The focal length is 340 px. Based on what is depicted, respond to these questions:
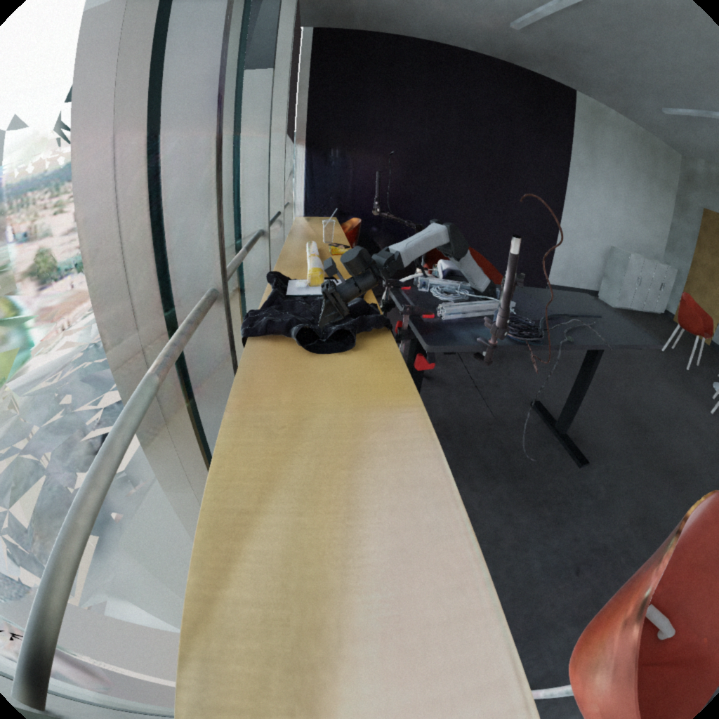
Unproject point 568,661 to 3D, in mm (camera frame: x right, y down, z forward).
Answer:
(736, 1065, 680)

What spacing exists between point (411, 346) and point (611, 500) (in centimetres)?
135.9

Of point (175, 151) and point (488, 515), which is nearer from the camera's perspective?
point (175, 151)

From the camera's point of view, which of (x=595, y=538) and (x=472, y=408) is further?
(x=472, y=408)

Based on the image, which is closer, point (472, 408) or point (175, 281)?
point (175, 281)

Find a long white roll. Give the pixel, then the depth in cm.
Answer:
(317,269), 137.2 cm

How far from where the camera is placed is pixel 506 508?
1.326 meters

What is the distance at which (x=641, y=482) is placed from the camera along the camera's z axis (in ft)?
4.519

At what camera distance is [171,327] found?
897mm

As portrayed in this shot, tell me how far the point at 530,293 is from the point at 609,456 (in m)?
1.134

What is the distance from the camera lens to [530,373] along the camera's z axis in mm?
2342

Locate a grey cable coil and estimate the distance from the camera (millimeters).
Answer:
[448,295], 1186 millimeters

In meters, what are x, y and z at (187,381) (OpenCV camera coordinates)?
(-0.560, 0.072, 0.999)

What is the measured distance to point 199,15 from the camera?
0.454 m

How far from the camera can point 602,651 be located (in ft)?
1.117

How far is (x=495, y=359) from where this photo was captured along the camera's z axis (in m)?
2.492

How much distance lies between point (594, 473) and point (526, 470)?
44.5cm

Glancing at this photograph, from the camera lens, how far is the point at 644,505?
124.2 cm

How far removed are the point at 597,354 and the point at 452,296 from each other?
920 millimetres

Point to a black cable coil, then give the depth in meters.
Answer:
[536,338], 0.940 meters
